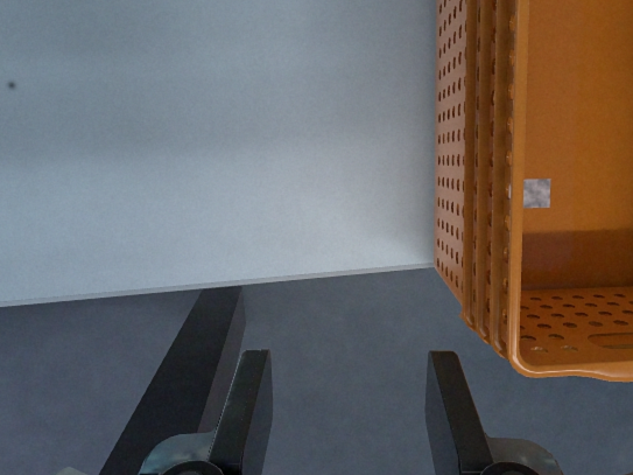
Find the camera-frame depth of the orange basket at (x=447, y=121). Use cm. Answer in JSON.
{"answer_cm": 36.0}
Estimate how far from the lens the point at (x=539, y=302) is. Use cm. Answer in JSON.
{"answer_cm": 33.3}
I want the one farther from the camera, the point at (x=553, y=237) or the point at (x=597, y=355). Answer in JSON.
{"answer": "point at (x=553, y=237)"}
